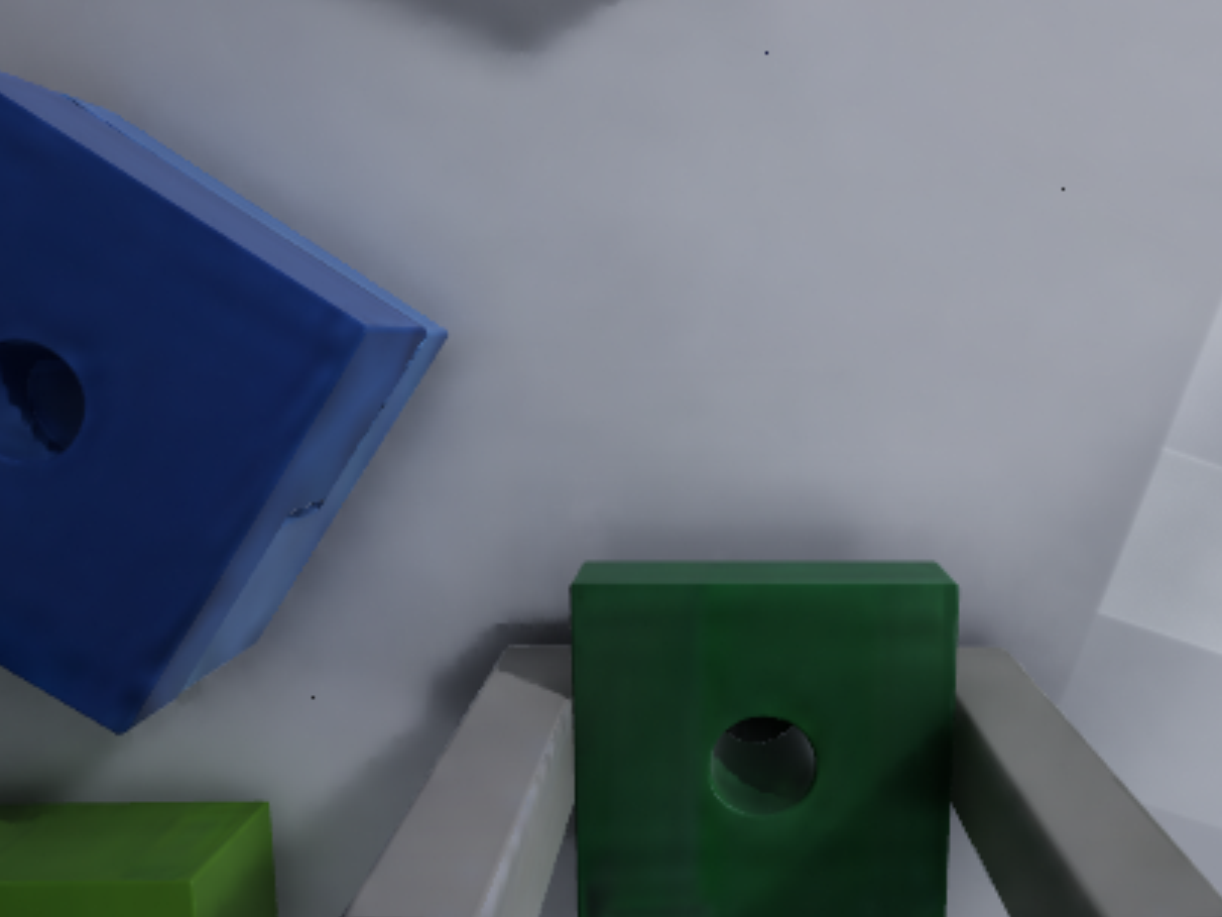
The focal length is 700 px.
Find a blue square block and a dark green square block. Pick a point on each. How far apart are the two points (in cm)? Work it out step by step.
Blue square block: pixel (186, 428), depth ≈ 9.5 cm
Dark green square block: pixel (869, 800), depth ≈ 11.0 cm
Gap in the image plane ≈ 11.3 cm
Depth gap = 11.0 − 9.5 = 1.5 cm
Distance = √(gap in the image plane² + depth gap²) = √(11.3² + 1.5²) = 11.4 cm
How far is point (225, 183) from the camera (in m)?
0.122
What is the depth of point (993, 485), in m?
0.128
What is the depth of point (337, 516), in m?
0.128
